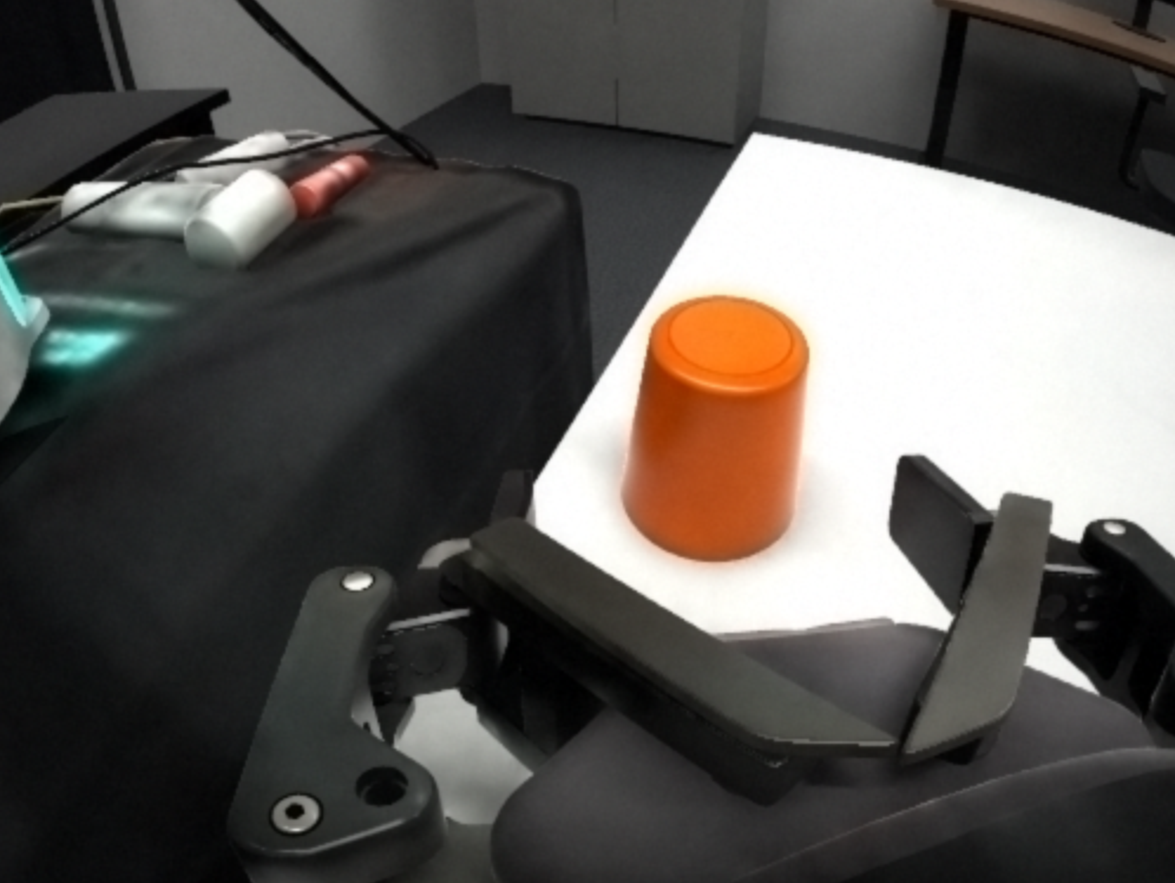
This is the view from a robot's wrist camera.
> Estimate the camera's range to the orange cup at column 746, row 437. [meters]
0.237 meters.
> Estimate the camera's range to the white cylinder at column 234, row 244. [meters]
0.341 meters.
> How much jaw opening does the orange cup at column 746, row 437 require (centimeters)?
6.5 centimeters.
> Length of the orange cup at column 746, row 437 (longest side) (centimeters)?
10.4 centimeters.
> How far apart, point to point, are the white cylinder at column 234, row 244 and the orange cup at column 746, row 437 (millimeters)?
278 millimeters.
